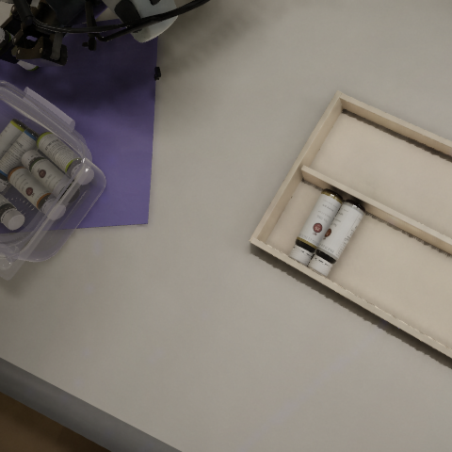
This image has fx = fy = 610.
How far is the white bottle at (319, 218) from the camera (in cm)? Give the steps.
Actual span ≈ 6.4 cm
Opposite edges: (304, 248), (334, 192)
Span in pixels = √((334 − 304)² + (248 − 192)²) = 64 px
Depth = focal length × actual span ÷ span in pixels = 610 × 6.4 ÷ 64 = 61.0 cm
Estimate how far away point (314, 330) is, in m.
0.606
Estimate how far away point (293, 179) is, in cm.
62.5
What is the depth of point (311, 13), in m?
0.694
